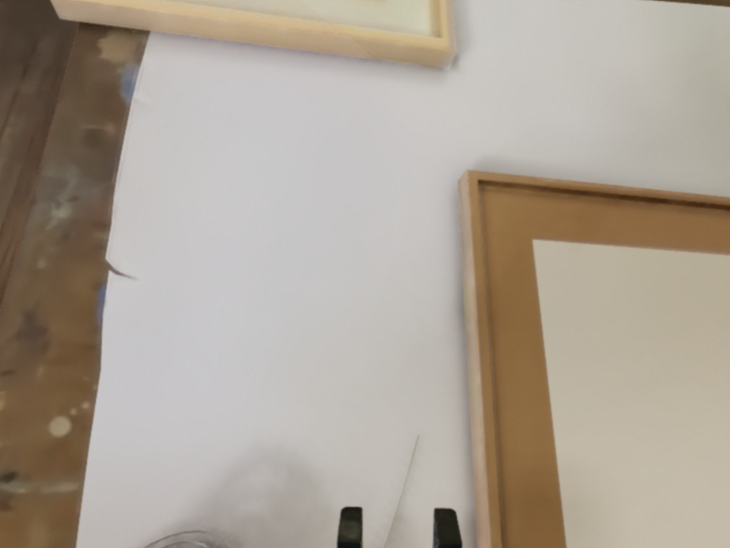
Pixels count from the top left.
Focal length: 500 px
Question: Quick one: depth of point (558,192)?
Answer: about 13.2 inches

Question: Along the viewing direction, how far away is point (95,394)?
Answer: about 10.3 inches

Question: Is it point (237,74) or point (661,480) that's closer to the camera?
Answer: point (661,480)

